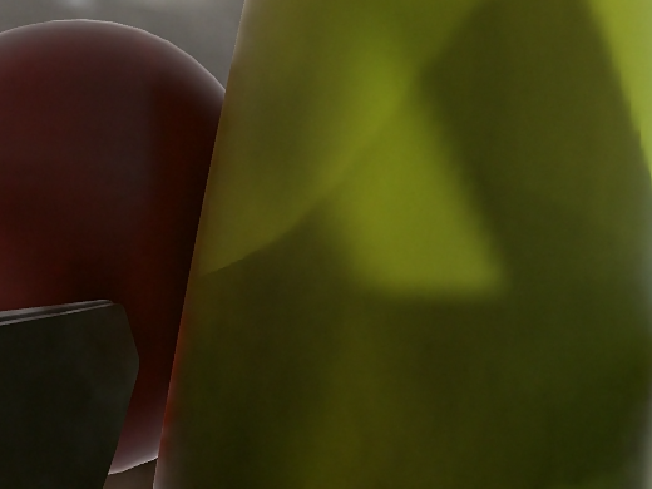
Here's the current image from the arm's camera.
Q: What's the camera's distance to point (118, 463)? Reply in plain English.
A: Estimated at 12.9 cm.
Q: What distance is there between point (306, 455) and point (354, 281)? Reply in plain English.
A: ~1.8 cm
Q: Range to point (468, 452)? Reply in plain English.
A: I'd say 7.0 cm.
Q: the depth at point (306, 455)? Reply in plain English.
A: I'd say 7.2 cm.
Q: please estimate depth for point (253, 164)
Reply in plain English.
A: Approximately 8.5 cm.
